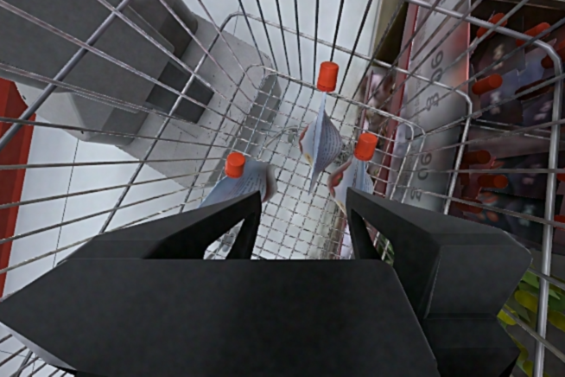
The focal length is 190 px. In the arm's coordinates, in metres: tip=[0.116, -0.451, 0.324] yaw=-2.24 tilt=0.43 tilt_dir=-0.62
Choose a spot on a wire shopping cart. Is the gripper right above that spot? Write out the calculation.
Wire shopping cart: at (537, 42)
Where the gripper would land: (309, 180)
Offset right in the picture ≈ 0.163 m
Offset up in the picture ≈ 0.106 m
Picture right, in the arm's axes = (cos(yaw), sin(yaw)) = (cos(-2.24), sin(-2.24)) = (-0.620, -0.784)
Picture up, in the arm's axes = (-sin(yaw), cos(yaw)) = (0.784, -0.620)
Move = offset right · picture right + offset up · picture up = 0.163 · (-0.620, -0.784) + 0.106 · (0.784, -0.620) = (-0.018, -0.194) m
Target = tip + move = (0.116, -0.451) + (-0.018, -0.194) = (0.098, -0.645) m
Distance to move = √((-0.018)² + (-0.194)²) = 0.195 m
Lined up (within 0.02 m)? 0.195 ≥ 0.02, so no
